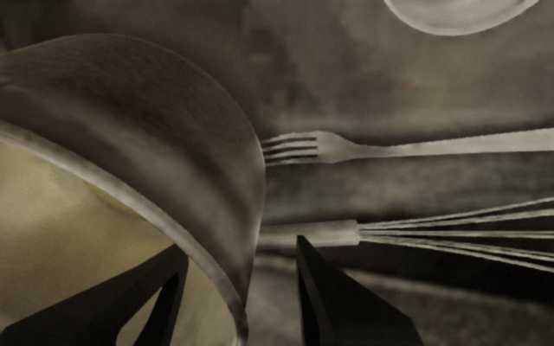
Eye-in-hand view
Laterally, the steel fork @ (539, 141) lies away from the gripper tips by 16.6 cm to the right.
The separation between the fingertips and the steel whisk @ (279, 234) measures 9.9 cm.
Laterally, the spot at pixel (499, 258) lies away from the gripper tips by 15.4 cm to the right.
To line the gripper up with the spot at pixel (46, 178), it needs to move 14.5 cm to the left.
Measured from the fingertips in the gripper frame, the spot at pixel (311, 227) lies 4.2 cm to the right, 4.4 cm down and 7.9 cm forward.
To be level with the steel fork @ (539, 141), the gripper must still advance 5.3 cm.
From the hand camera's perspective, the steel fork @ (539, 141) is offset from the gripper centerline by 3.4 cm up.
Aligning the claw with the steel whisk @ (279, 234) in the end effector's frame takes 1.8 cm to the right and 5.3 cm down.
